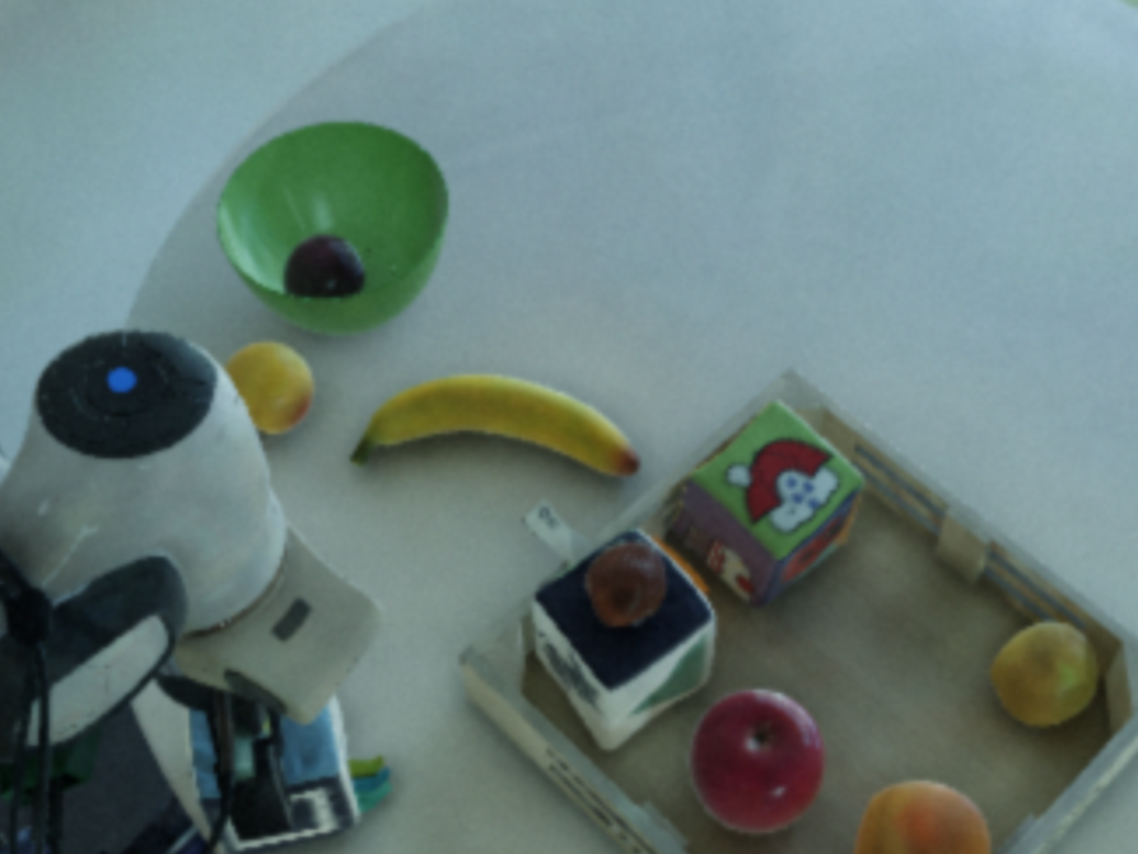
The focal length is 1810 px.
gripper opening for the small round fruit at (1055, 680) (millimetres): 58
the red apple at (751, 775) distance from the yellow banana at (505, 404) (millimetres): 299
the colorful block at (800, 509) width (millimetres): 107
